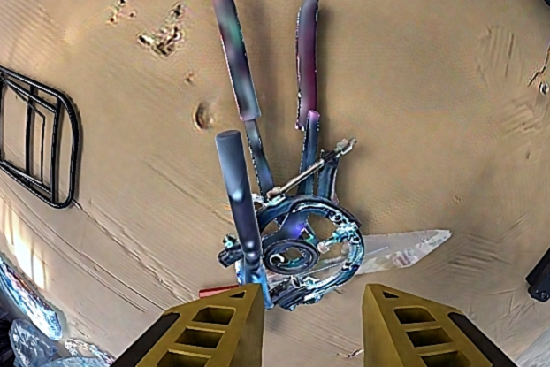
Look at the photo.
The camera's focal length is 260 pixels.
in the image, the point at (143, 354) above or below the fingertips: Below
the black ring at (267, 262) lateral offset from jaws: 3.5 cm to the left
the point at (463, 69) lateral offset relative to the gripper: 12.0 cm to the right
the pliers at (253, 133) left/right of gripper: Left
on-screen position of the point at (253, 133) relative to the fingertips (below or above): Above
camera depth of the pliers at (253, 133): 17.3 cm
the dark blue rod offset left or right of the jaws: 4.7 cm to the left
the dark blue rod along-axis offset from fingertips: 7.6 cm
